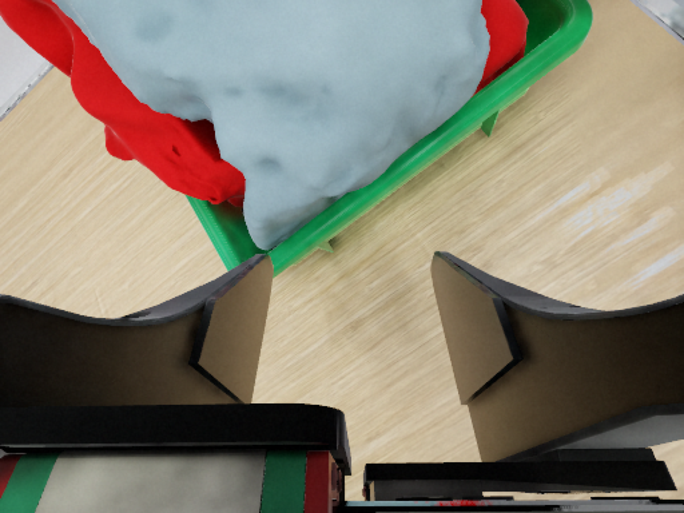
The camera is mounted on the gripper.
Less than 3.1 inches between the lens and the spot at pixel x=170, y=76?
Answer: no
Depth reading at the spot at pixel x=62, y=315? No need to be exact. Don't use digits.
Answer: two inches
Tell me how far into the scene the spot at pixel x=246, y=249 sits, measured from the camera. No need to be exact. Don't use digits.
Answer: nine inches
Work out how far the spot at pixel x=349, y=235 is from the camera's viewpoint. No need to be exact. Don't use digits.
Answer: ten inches
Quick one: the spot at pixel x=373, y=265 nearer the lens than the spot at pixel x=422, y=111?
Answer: no
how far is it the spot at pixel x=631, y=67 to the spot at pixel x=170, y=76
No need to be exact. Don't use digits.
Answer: eleven inches
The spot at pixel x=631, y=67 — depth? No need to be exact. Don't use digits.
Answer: nine inches
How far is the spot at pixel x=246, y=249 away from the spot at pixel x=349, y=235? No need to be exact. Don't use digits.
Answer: three inches
